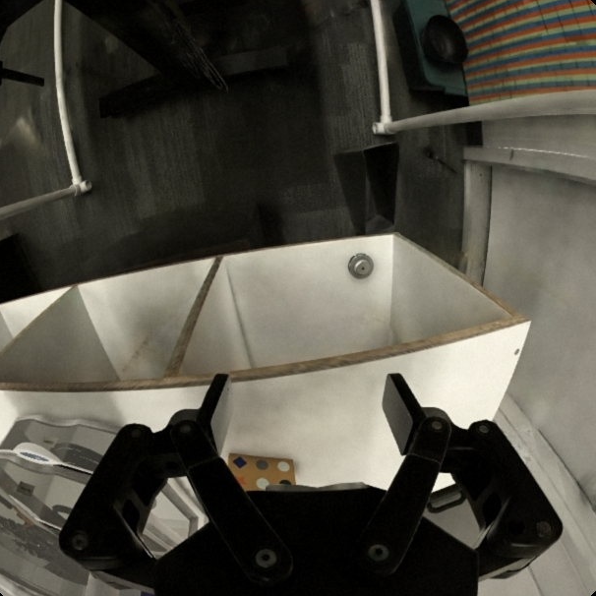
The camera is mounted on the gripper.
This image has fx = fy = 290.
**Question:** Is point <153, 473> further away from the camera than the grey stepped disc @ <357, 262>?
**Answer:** no

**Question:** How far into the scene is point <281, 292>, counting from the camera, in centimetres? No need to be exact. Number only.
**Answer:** 49

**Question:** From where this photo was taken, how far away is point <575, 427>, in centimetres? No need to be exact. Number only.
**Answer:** 57

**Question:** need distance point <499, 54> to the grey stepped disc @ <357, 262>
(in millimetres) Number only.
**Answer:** 732

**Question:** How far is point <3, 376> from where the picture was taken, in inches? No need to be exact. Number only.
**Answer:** 9

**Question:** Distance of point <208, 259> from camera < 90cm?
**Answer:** yes

